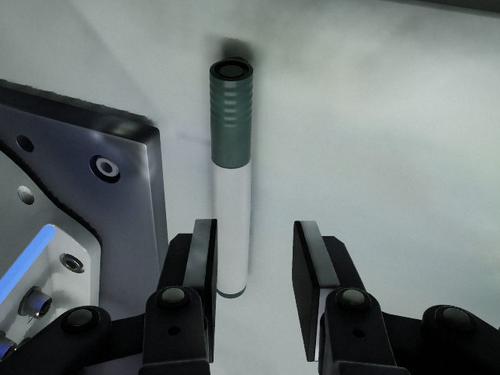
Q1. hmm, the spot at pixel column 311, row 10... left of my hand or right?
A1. Right.

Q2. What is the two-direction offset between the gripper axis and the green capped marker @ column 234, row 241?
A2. Left: 0.7 cm, then down: 4.0 cm.

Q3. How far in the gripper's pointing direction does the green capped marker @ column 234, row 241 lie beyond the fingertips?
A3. 7.3 cm.

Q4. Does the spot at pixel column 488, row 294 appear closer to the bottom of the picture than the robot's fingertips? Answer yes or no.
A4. Yes.

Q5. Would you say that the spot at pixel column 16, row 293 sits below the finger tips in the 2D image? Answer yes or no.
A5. Yes.

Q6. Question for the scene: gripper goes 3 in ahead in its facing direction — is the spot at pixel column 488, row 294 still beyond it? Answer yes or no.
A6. No.

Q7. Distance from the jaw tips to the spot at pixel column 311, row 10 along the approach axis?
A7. 4.6 cm.

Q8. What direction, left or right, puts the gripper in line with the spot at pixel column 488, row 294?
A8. Right.

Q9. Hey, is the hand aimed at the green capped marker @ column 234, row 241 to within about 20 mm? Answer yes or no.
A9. No.

